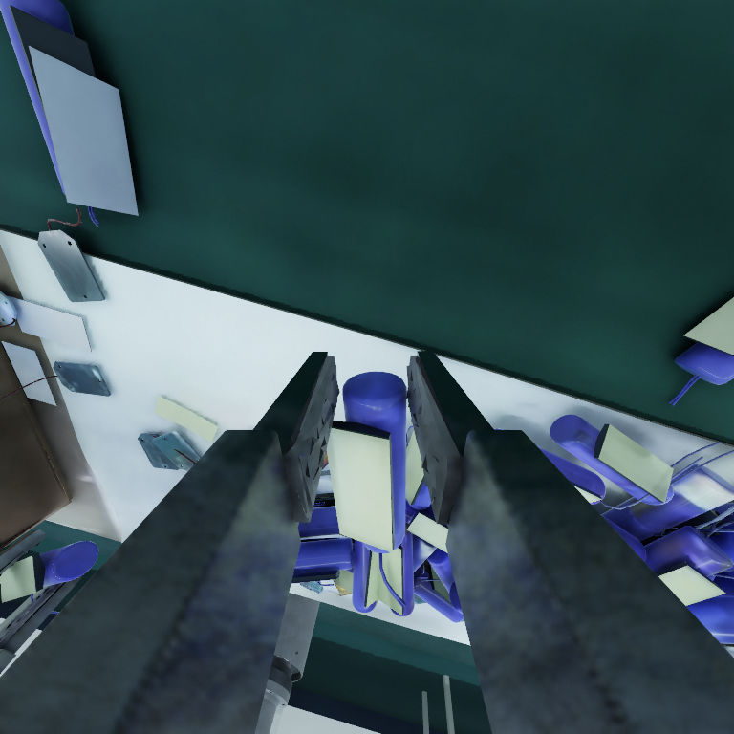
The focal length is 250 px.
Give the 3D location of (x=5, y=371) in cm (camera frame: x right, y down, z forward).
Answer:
(-26.1, 0.3, 18.1)

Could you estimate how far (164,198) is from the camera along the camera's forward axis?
4.98 inches

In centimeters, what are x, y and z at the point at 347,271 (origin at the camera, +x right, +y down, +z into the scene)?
(-1.0, -4.9, 13.0)

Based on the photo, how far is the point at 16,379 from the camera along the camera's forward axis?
0.188 metres

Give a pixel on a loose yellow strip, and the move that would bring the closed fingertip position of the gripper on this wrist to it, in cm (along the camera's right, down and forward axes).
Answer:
(187, 418), offset (-13.0, 3.4, 10.6)

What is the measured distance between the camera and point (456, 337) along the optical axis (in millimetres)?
138

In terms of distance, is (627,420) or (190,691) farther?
(627,420)

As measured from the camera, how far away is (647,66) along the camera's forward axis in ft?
0.286

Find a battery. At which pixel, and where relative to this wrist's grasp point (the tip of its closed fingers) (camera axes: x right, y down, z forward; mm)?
(372, 391), offset (0, 3, -6)

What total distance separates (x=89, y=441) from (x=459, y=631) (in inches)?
15.86

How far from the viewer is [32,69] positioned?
91 millimetres

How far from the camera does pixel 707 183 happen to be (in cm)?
9.8

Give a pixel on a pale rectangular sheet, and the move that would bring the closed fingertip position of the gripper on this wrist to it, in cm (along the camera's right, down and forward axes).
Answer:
(110, 184), offset (-12.0, -8.7, 4.2)

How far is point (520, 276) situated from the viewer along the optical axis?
12.0 cm

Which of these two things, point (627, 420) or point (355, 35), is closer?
point (355, 35)

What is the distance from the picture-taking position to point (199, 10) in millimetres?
96

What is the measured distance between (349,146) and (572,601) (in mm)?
145

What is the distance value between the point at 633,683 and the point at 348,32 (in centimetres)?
16.4

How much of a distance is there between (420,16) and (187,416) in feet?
0.772

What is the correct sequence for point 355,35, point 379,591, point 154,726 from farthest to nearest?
point 379,591, point 355,35, point 154,726
